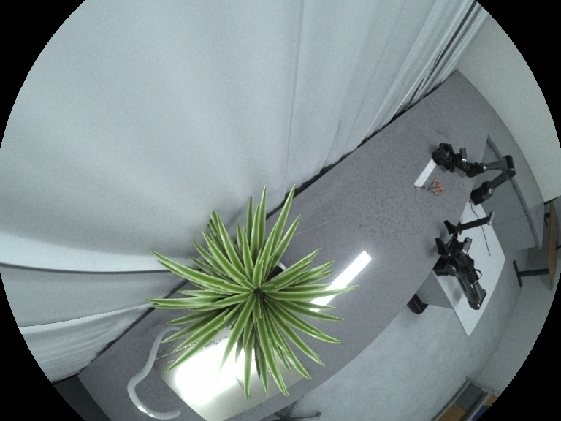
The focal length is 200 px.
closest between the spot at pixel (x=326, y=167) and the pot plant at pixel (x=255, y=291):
The pot plant at pixel (x=255, y=291)
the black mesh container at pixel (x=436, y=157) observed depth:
76 centimetres
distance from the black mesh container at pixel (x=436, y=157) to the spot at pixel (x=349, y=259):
71 centimetres
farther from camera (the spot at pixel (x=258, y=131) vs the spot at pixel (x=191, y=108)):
The spot at pixel (x=258, y=131)
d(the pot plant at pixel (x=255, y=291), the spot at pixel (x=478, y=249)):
131 centimetres
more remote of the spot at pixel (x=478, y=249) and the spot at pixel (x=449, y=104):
The spot at pixel (x=449, y=104)
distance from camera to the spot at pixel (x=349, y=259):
67 centimetres
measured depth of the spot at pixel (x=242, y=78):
18 centimetres
